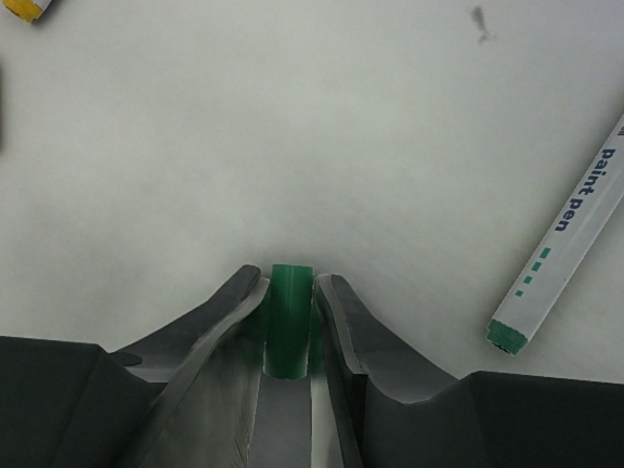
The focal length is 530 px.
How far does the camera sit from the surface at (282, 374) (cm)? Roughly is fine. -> 14
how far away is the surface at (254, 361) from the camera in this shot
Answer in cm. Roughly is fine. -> 11
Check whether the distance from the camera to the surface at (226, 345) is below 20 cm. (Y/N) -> Y.
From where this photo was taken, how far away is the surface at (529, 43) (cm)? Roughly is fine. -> 17
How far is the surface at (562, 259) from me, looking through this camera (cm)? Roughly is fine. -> 16
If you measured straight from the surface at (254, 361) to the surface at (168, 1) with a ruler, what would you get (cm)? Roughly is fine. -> 12
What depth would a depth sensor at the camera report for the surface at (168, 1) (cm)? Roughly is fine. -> 17
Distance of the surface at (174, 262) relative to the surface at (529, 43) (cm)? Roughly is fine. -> 13
